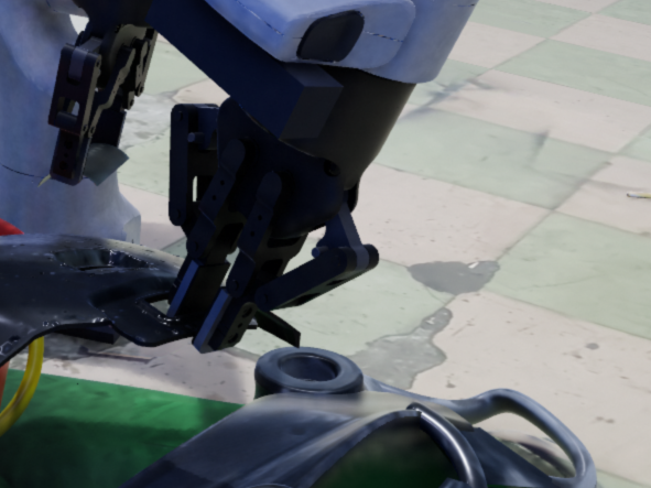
> Need depth of the surface at [565, 413] from the camera.
Around 4.4 feet.
> How far is the surface at [173, 213] to the surface at [420, 273]?
Around 2.9 feet.
> What's the camera's distance to the surface at [42, 394]?
Around 4.1 feet.
